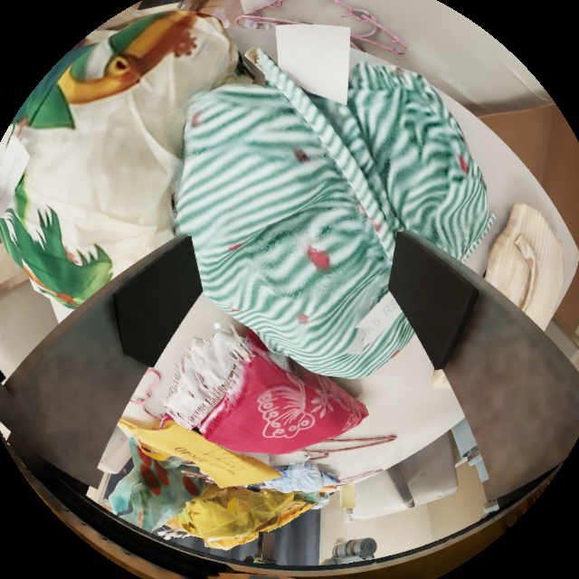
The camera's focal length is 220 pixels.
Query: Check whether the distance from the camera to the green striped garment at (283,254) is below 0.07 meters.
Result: no
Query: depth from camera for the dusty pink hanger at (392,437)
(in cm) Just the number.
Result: 36.2
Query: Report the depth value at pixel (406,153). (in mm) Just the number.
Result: 91
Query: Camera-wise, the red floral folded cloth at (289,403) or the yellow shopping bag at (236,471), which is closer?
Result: red floral folded cloth
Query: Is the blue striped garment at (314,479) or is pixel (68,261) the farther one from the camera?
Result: blue striped garment at (314,479)
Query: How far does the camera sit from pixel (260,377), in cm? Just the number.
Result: 18.7
